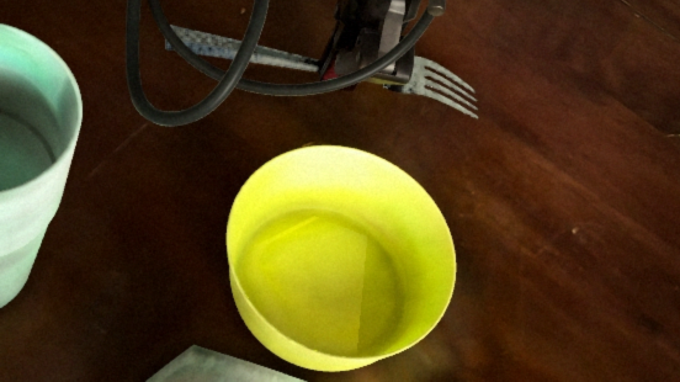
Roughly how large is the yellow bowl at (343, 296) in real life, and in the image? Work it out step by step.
True size ≈ 11.8 cm
Edges: (228, 258), (455, 258)
Size in pixels = 455 - 228 = 227 px
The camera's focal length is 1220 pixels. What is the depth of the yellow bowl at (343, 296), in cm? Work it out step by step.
Distance = focal length × true size / size in pixels = 1220 × 11.8 / 227 = 63.4 cm
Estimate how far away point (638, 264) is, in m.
0.730
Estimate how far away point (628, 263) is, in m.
0.728
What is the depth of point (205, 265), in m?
0.642
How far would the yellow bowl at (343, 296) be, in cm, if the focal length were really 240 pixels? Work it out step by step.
Distance = focal length × true size / size in pixels = 240 × 11.8 / 227 = 12.5 cm
